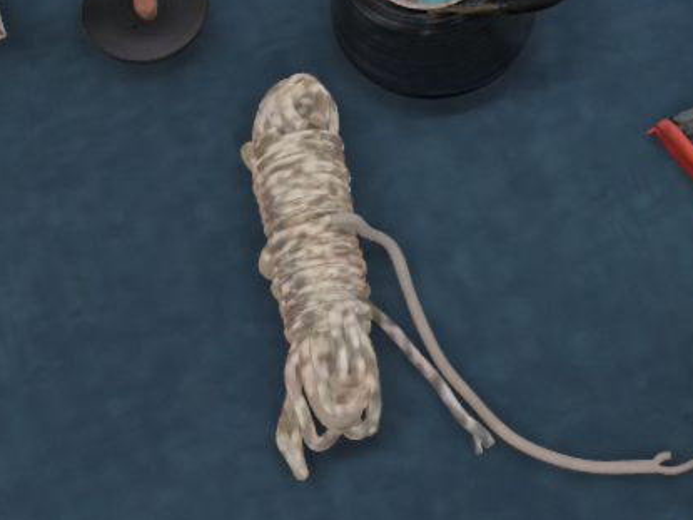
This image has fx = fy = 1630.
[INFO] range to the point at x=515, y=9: 708 millimetres
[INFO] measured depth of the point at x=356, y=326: 681 millimetres
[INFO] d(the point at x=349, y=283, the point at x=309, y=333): 27 millimetres
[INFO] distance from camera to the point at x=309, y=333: 690 millimetres
